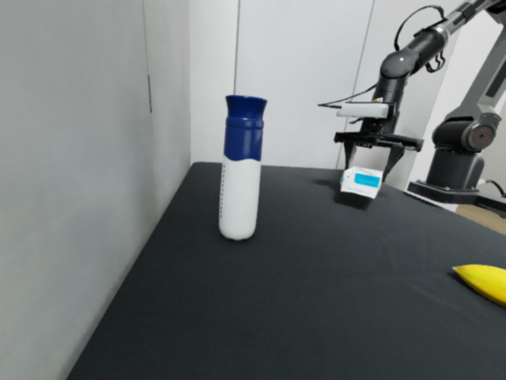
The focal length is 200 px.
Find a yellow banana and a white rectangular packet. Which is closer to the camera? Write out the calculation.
Yellow banana: at (494, 279), depth ≈ 20.4 cm
White rectangular packet: at (367, 178), depth ≈ 38.0 cm
Depths: 20.4 < 38.0
Closer: yellow banana
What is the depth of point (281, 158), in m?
0.752
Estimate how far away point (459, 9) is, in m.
0.392
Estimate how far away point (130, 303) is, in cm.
17.0
